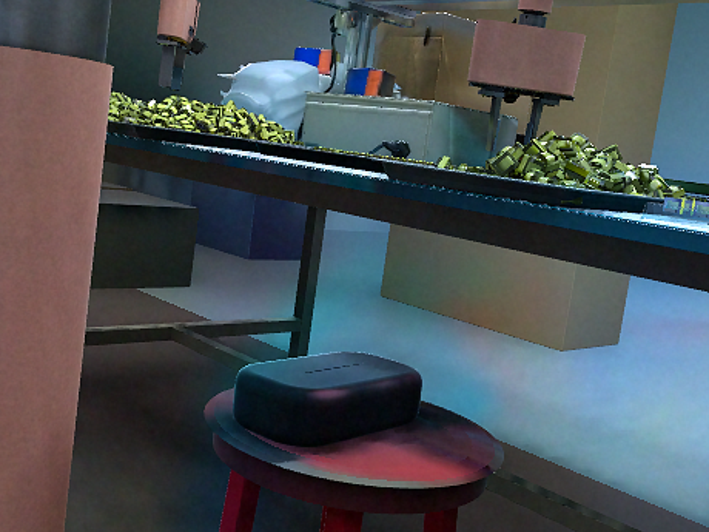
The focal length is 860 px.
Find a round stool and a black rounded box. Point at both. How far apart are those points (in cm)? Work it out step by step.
Round stool: pixel (420, 474), depth ≈ 83.3 cm
Black rounded box: pixel (273, 392), depth ≈ 86.3 cm
Offset across the image ≈ 16.2 cm
Depth offset = 86.3 − 83.3 = 3.0 cm
Straight-line distance = √(offset across the image² + depth offset²) = √(16.2² + 3.0²) = 16.5 cm
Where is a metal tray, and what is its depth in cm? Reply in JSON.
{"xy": [514, 187], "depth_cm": 91.9}
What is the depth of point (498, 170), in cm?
95.0
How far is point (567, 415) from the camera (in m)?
2.745
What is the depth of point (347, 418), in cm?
88.3
